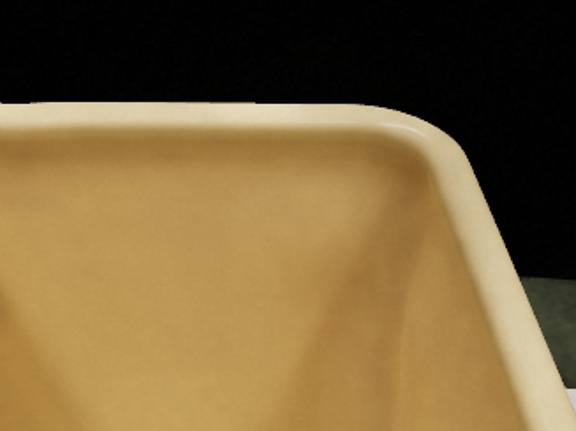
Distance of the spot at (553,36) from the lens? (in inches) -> About 48.8 in from the camera.
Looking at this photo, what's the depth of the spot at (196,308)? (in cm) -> Roughly 18.5 cm from the viewpoint.
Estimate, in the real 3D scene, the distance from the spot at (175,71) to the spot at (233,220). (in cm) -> About 109.5 cm apart.
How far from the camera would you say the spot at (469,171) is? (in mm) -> Somewhere near 160 mm.
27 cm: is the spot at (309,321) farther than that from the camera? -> No
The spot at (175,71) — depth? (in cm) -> Around 125.7 cm.
